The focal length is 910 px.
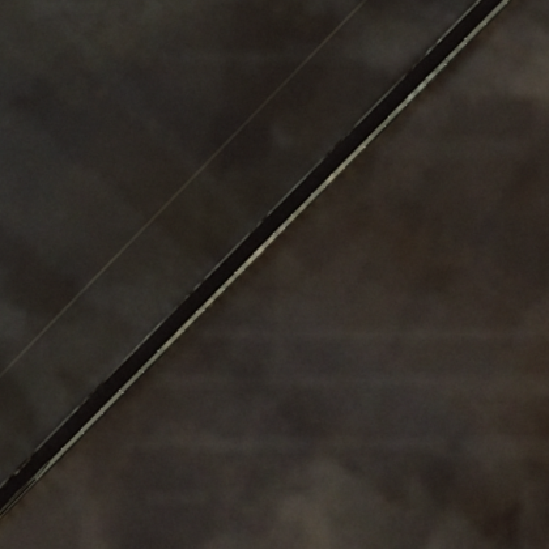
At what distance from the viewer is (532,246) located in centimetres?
17.3

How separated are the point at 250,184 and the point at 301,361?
33 mm

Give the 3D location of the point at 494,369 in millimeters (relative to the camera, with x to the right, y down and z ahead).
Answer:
(40, 18, 171)

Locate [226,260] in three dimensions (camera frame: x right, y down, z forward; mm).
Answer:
(-11, -3, 210)

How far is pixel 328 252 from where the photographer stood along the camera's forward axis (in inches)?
6.63

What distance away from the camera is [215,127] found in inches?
6.62

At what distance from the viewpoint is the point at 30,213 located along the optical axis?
0.534ft

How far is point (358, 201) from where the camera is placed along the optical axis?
0.169 m

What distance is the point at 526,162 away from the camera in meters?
0.174

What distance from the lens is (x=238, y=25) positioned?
170 millimetres

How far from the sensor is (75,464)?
0.160 meters

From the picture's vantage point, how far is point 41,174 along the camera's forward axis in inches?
6.44

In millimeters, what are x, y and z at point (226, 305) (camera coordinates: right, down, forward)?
(-9, 6, 165)

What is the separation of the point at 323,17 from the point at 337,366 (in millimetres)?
61
